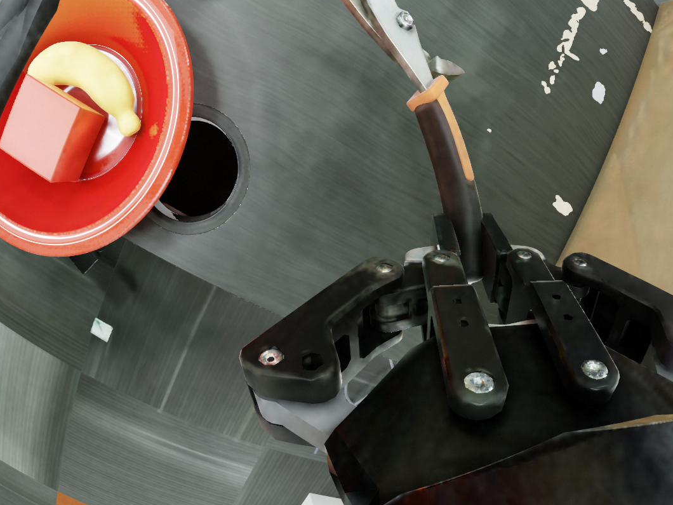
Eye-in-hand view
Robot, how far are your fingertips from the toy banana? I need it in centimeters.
Approx. 21.9 centimetres.
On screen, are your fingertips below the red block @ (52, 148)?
Yes.
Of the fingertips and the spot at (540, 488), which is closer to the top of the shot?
The fingertips.
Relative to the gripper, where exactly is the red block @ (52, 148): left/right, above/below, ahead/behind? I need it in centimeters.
22.2 centimetres to the left, 4.3 centimetres up and 1.5 centimetres forward.
